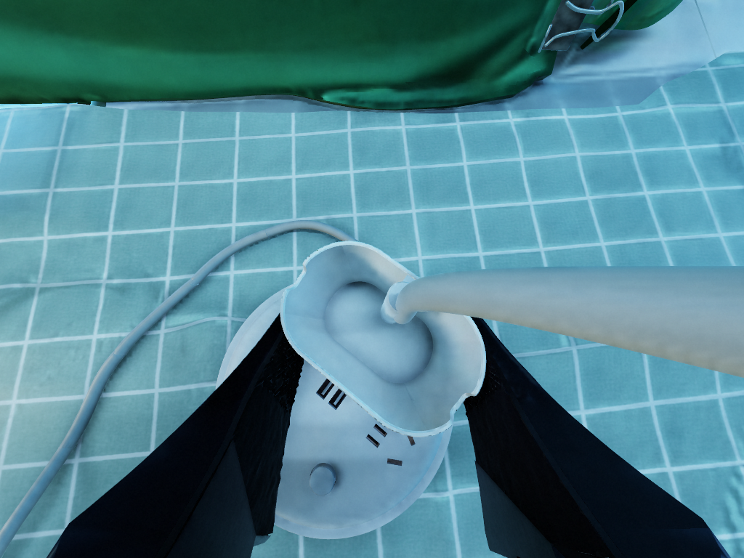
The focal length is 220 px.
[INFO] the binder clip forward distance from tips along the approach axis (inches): 6.3
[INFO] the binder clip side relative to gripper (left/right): right
